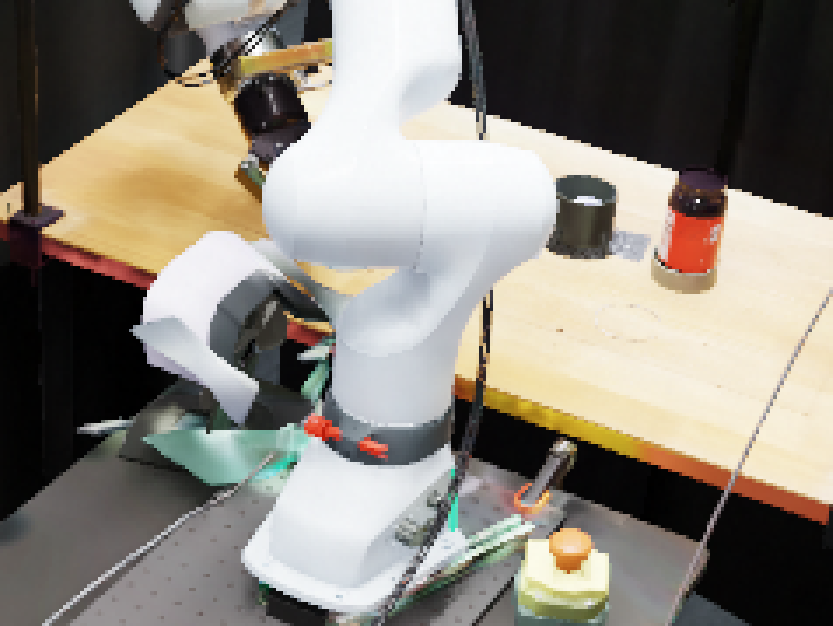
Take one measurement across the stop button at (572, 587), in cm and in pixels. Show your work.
Real span ≈ 8.8 cm
Endpoints: (514, 587), (609, 587)
Span in pixels = 609 - 514 = 95 px
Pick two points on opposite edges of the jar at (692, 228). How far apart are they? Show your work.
Real span ≈ 12.4 cm
Endpoints: (684, 272), (705, 167)
Span in pixels = √((705 - 684)² + (272 - 167)²) = 107 px
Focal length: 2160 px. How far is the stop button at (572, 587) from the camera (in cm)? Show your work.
Depth = focal length × real span / span in pixels = 2160 × 8.8 / 95 = 200.1 cm
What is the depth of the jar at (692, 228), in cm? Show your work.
Depth = focal length × real span / span in pixels = 2160 × 12.4 / 107 = 250.3 cm
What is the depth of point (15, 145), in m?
2.631
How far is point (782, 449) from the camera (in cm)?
230.5
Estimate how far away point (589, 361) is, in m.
2.402
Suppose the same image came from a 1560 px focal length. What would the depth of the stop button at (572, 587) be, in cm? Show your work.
Depth = focal length × real span / span in pixels = 1560 × 8.8 / 95 = 144.5 cm
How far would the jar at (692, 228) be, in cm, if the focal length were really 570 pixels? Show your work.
Depth = focal length × real span / span in pixels = 570 × 12.4 / 107 = 66.1 cm
